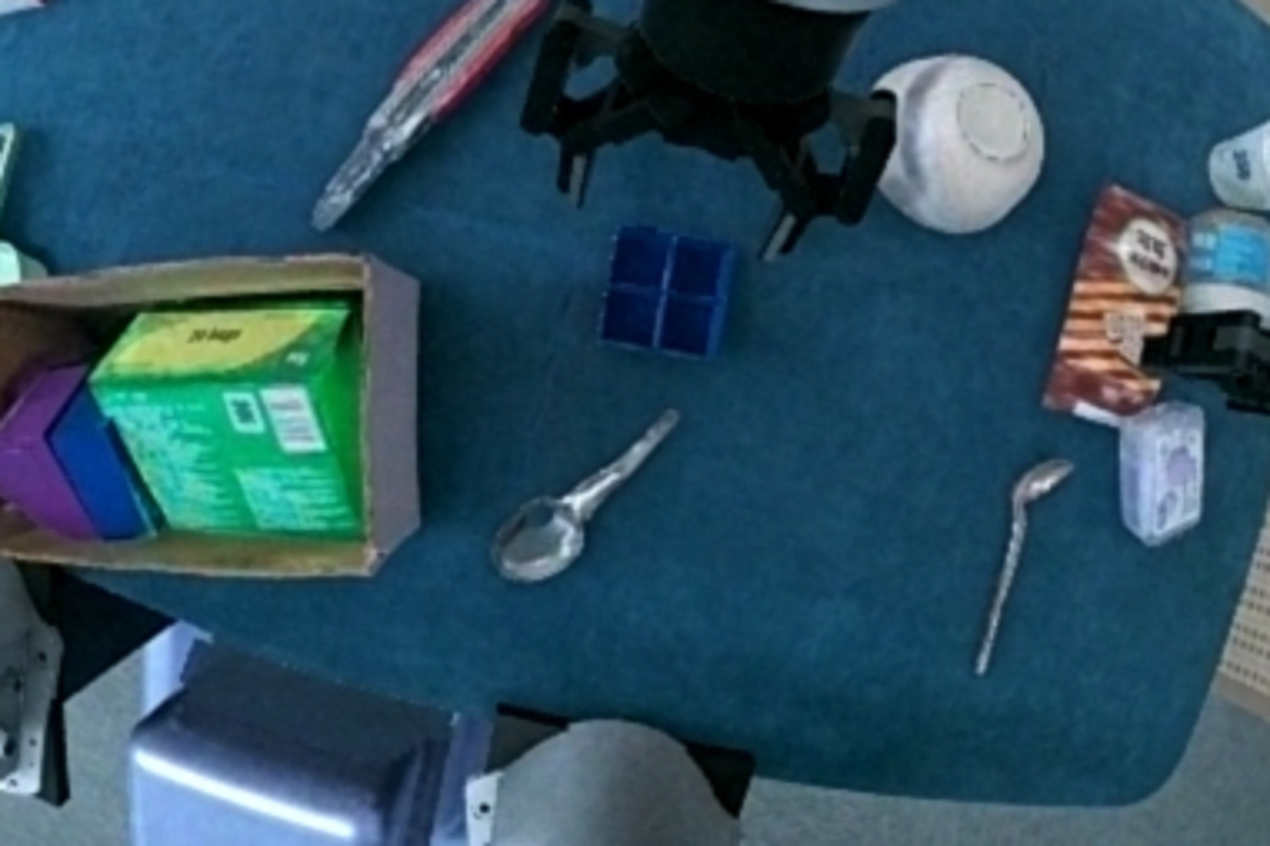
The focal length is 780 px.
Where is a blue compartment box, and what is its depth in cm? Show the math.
Position in the image: (648, 271)
Opposite edges: (607, 282), (726, 302)
Apparent size = sqrt((726 - 607)^2 + (302 - 282)^2) = 121 px
True size ≈ 6.4 cm
Distance = focal length * true size / apparent size = 780 * 6.4 / 121 = 41.3 cm
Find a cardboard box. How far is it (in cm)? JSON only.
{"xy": [15, 351], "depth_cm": 31.1}
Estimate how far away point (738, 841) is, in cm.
48.0
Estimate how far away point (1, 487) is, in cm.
29.4
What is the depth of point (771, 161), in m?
0.29
